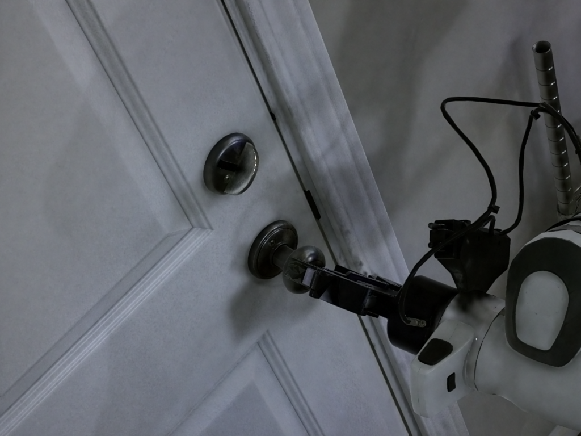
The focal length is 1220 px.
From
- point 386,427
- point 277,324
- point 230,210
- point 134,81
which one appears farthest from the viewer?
point 386,427

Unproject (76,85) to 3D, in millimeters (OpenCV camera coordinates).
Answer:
(-175, -108, 1000)

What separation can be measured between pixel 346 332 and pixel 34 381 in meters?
0.442

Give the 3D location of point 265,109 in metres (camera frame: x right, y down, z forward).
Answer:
(-0.024, -0.104, 1.177)

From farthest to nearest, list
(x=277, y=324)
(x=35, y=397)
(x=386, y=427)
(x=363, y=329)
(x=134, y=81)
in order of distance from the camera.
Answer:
(x=386, y=427) → (x=363, y=329) → (x=277, y=324) → (x=35, y=397) → (x=134, y=81)

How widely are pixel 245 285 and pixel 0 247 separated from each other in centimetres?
32.5

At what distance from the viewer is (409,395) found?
1.594 m

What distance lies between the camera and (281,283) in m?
1.315

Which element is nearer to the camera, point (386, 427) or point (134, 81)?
point (134, 81)

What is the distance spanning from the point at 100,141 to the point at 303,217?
311 millimetres

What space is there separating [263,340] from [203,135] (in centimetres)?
30.7

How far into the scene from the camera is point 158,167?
3.682ft

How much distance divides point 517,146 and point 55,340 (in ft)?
2.258

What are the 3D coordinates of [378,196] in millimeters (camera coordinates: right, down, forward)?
(96, -23, 1332)

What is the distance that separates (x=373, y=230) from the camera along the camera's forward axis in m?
1.356

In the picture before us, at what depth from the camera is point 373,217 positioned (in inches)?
52.98

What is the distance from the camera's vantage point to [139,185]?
3.616ft

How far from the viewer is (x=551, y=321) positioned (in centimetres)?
103.9

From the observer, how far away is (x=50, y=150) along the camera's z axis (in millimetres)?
1010

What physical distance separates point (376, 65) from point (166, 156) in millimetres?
268

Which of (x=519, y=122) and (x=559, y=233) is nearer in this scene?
(x=559, y=233)

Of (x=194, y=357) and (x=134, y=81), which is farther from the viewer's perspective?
(x=194, y=357)

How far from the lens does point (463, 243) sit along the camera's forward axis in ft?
3.628
